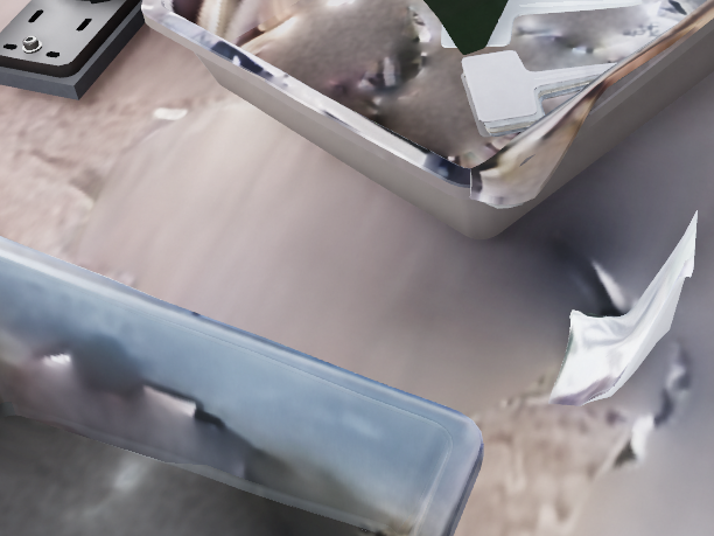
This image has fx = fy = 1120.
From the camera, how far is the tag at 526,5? 22.4in
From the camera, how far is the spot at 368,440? 19.1in
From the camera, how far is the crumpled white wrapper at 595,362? 21.3in
